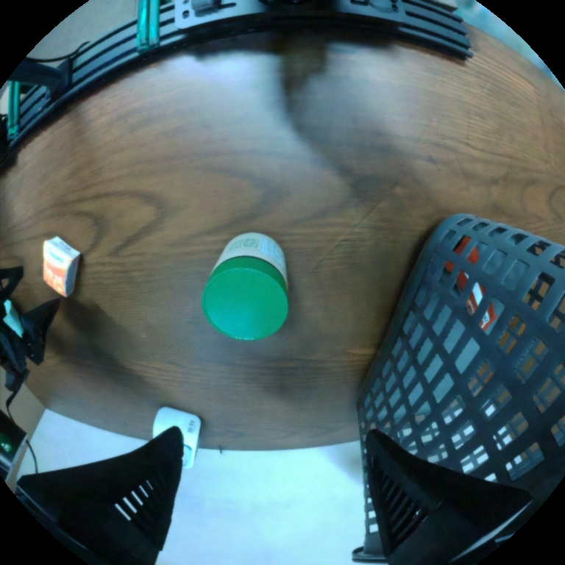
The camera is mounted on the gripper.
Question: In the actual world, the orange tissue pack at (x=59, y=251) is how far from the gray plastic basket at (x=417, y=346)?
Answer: 422 mm

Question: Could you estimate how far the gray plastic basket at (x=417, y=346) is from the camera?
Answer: 197 mm

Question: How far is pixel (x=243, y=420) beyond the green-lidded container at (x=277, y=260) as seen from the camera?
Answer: 211 mm

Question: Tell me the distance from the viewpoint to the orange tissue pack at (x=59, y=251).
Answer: 200 mm

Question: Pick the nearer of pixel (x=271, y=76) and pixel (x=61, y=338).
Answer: pixel (x=271, y=76)

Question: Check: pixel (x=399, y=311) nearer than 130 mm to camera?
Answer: no

